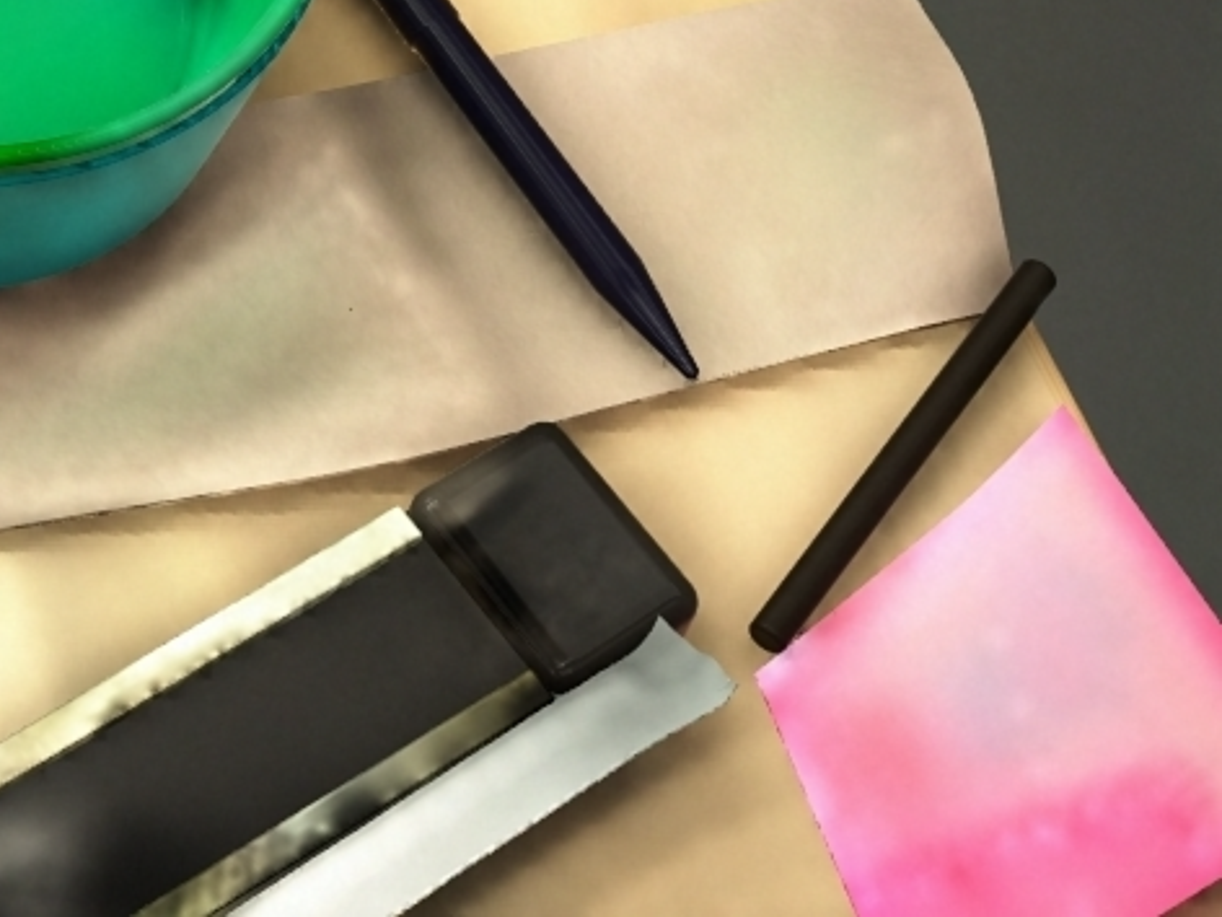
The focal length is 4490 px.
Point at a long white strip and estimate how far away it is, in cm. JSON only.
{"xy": [656, 687], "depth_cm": 66.9}
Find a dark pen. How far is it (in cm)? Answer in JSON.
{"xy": [617, 278], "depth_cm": 71.5}
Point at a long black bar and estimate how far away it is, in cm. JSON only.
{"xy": [469, 633], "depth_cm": 67.8}
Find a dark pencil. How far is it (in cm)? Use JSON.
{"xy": [798, 604], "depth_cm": 69.3}
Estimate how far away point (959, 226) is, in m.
0.73
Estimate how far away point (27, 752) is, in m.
0.66
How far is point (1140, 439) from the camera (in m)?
1.90
